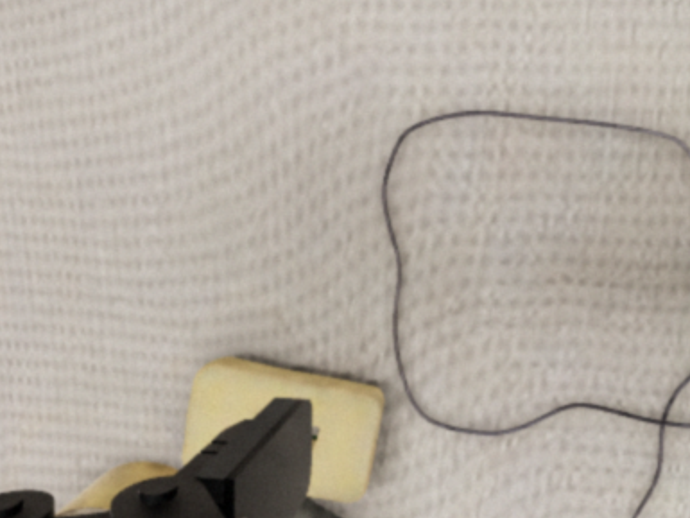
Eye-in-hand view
How far off is point (15,506) from whoever took this picture?
A: 38 cm
B: 20 cm
C: 10 cm
Answer: C: 10 cm
how far is it point (269,262) to point (15,506)
A: 48 cm
B: 33 cm
Answer: B: 33 cm
what is distance between point (436,266) and point (262,490)
A: 29 cm
B: 55 cm
Answer: A: 29 cm
Guess how far point (436,266) is from the lens.
A: 70 cm
B: 41 cm
Answer: B: 41 cm
Out of point (262,490) and point (269,262), which is closer in?
A: point (269,262)
B: point (262,490)
Answer: B: point (262,490)
Tell me how far into the scene point (124,302) sits, measured from the camera.
A: 71 cm
B: 47 cm
C: 108 cm
Answer: B: 47 cm
How far apart are point (221,336) and point (124,302) in real space, point to point?
A: 9 cm
B: 13 cm
C: 6 cm
Answer: C: 6 cm
Has point (287,359) got more than 90 cm of space between it and the camera?
A: No
B: Yes
Answer: A: No
